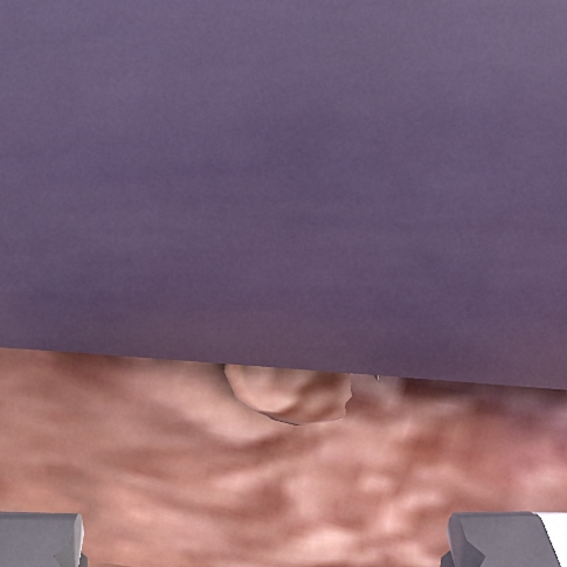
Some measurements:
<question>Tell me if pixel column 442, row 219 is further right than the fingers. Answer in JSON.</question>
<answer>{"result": true}</answer>
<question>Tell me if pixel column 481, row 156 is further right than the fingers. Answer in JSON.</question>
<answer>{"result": true}</answer>
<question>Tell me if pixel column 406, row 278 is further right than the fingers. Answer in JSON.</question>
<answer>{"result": true}</answer>
